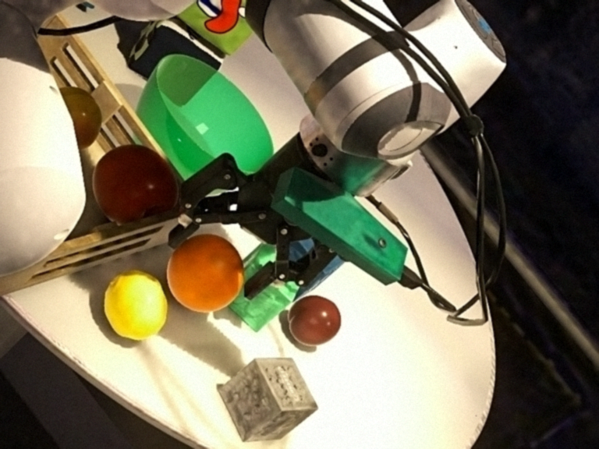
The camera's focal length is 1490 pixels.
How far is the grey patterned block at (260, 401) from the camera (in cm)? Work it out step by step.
Actual size: about 7.5 cm
Edge pixels: (231, 417), (304, 379)
Apparent size = sqrt((304 - 231)^2 + (417 - 379)^2) = 82 px
Depth = focal length * actual size / apparent size = 1490 * 7.5 / 82 = 136.3 cm
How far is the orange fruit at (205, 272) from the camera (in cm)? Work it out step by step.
Actual size: about 7.2 cm
Edge pixels: (178, 300), (233, 245)
Apparent size = sqrt((233 - 178)^2 + (300 - 245)^2) = 78 px
Depth = focal length * actual size / apparent size = 1490 * 7.2 / 78 = 137.5 cm
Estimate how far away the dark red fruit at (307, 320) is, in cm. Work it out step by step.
Actual size: about 5.3 cm
Edge pixels: (288, 320), (341, 320)
Apparent size = 341 - 288 = 53 px
Depth = focal length * actual size / apparent size = 1490 * 5.3 / 53 = 149.0 cm
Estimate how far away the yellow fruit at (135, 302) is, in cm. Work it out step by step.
Actual size: about 5.9 cm
Edge pixels: (135, 270), (135, 339)
Apparent size = 339 - 270 = 69 px
Depth = focal length * actual size / apparent size = 1490 * 5.9 / 69 = 127.4 cm
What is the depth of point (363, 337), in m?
1.585
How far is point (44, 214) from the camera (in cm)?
75.3
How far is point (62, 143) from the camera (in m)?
0.765
